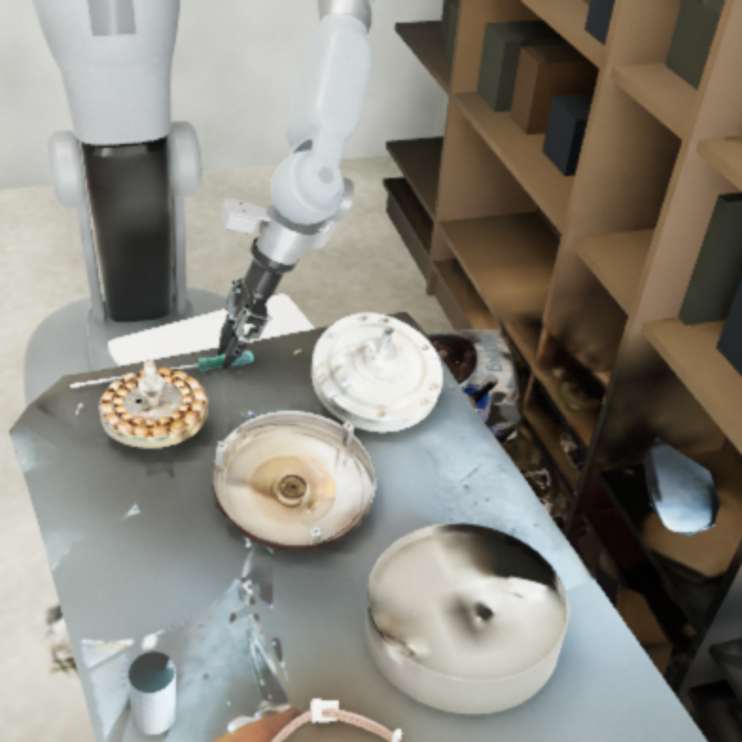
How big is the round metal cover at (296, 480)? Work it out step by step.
Real size ≈ 20.9 cm
Edge pixels: (212, 480), (376, 480)
Size in pixels = 376 - 212 = 164 px
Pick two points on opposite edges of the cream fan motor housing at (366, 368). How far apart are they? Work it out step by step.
Real size ≈ 18.8 cm
Edge pixels: (314, 346), (437, 399)
Size in pixels = sqrt((437 - 314)^2 + (399 - 346)^2) = 134 px
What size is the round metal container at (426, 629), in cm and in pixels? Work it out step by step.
Real size ≈ 21.7 cm
Edge pixels: (367, 590), (561, 646)
Size in pixels = sqrt((561 - 367)^2 + (646 - 590)^2) = 202 px
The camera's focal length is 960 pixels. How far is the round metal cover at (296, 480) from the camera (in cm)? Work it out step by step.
Distance from the camera = focal length * real size / size in pixels = 960 * 20.9 / 164 = 122.3 cm
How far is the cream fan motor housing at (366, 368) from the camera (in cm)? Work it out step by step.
Distance from the camera = focal length * real size / size in pixels = 960 * 18.8 / 134 = 134.7 cm
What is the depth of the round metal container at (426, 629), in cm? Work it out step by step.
Distance from the camera = focal length * real size / size in pixels = 960 * 21.7 / 202 = 103.1 cm
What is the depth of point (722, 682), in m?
1.76
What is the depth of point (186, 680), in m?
1.04
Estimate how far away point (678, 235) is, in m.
1.62
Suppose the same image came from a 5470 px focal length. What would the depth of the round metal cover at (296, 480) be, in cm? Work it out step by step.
Distance from the camera = focal length * real size / size in pixels = 5470 * 20.9 / 164 = 697.1 cm
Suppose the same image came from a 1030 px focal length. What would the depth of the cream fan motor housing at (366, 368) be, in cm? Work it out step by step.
Distance from the camera = focal length * real size / size in pixels = 1030 * 18.8 / 134 = 144.5 cm
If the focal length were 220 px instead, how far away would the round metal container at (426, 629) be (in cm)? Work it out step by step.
Distance from the camera = focal length * real size / size in pixels = 220 * 21.7 / 202 = 23.6 cm
